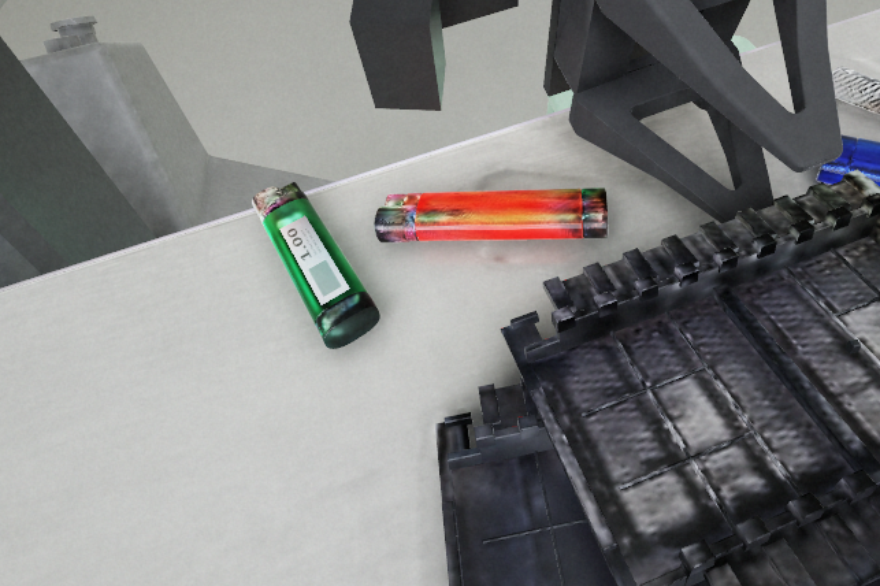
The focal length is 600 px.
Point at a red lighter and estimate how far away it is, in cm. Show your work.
Location: (471, 215)
Opposite edges: (375, 216), (607, 213)
Size in pixels = sqrt((607 - 375)^2 + (216 - 213)^2) = 232 px
Physical size ≈ 8.5 cm
Distance = focal length * physical size / size in pixels = 600 * 8.5 / 232 = 22.0 cm
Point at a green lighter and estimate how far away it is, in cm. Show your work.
Location: (344, 292)
Opposite edges: (289, 275), (340, 248)
Size in pixels = sqrt((340 - 289)^2 + (275 - 248)^2) = 58 px
Physical size ≈ 2.0 cm
Distance = focal length * physical size / size in pixels = 600 * 2.0 / 58 = 20.7 cm
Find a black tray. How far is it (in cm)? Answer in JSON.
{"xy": [786, 501], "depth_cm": 13.2}
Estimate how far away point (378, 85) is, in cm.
20.7
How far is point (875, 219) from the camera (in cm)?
17.5
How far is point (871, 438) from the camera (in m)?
0.14
